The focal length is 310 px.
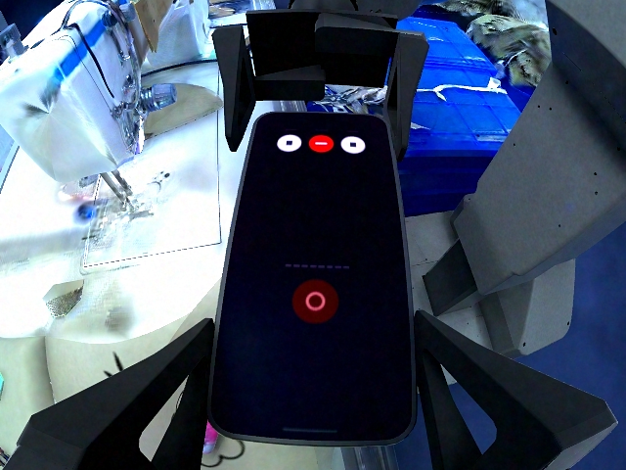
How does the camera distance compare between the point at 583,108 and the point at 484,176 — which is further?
the point at 484,176

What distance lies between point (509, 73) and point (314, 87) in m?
1.445

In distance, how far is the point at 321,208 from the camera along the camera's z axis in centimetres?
13.3

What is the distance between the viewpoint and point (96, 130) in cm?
19.0

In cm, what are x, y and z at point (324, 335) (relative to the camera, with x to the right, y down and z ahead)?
(0.4, 3.6, 10.8)

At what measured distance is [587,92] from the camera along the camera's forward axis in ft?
0.719

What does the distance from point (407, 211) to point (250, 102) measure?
84.7 centimetres

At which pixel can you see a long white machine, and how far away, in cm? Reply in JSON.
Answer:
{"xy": [76, 130], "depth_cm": 18.2}

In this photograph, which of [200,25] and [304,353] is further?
[200,25]

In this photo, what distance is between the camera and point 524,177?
1.208 feet

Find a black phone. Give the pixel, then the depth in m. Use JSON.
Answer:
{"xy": [317, 271], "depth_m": 0.119}

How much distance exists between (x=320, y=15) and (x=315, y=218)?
141 millimetres

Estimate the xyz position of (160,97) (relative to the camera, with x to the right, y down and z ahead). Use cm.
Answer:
(-13.6, -12.3, 23.9)

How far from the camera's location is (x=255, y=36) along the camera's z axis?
18.9cm

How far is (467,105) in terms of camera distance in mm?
790

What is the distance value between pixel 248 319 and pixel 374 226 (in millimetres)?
63

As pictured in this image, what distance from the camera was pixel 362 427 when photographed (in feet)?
0.300

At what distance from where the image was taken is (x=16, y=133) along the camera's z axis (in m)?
0.159

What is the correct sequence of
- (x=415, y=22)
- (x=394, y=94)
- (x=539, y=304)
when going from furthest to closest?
1. (x=415, y=22)
2. (x=539, y=304)
3. (x=394, y=94)
